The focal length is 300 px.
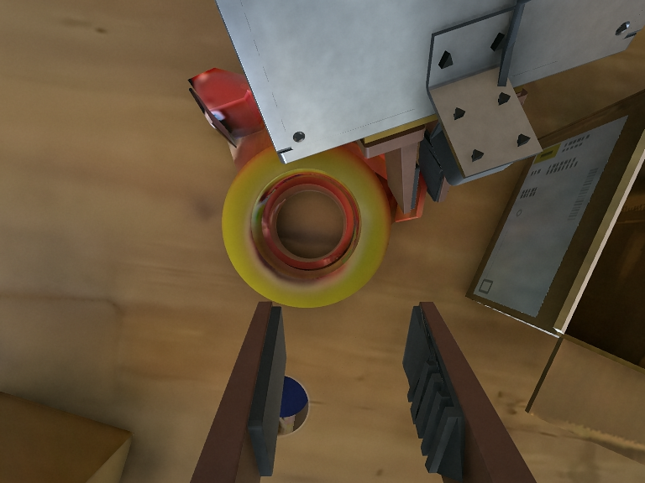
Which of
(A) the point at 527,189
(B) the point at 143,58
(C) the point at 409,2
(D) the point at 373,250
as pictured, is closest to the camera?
(C) the point at 409,2

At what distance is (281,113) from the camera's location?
0.100 m

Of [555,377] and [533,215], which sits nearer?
[555,377]

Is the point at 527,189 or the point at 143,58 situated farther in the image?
the point at 143,58

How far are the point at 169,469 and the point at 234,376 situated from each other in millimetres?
264

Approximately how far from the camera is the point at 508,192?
245mm

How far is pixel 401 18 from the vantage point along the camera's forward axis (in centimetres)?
8.6

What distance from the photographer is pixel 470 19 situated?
3.60 inches

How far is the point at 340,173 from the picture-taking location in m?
0.198

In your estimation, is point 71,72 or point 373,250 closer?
point 373,250

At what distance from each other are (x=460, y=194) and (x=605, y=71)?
0.154m

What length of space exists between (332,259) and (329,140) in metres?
0.112

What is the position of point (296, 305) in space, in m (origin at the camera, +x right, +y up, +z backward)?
(-0.018, -0.043, -0.200)

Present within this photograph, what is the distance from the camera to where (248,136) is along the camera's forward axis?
0.243 metres

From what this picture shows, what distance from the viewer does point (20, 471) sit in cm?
19.4

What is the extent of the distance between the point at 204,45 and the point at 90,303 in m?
0.234

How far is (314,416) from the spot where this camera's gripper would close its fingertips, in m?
0.190

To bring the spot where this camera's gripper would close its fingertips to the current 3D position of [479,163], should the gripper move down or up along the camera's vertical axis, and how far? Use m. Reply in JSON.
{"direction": "up", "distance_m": 0.057}

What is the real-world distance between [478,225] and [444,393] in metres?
0.210

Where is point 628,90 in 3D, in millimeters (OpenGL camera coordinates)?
(250, 124, -243)

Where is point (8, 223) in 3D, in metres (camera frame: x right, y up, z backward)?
(-0.261, 0.015, -0.248)

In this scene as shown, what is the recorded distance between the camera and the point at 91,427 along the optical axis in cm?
24.2

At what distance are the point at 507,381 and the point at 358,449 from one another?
0.449ft

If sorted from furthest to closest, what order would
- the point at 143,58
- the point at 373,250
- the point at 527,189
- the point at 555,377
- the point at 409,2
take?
the point at 143,58, the point at 527,189, the point at 373,250, the point at 555,377, the point at 409,2

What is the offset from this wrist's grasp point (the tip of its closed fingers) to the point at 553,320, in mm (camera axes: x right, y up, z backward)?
(112, -11, -55)

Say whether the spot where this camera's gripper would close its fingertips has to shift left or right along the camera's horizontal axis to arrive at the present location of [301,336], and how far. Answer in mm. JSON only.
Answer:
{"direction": "left", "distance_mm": 25}

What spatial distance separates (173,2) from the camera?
0.245 meters
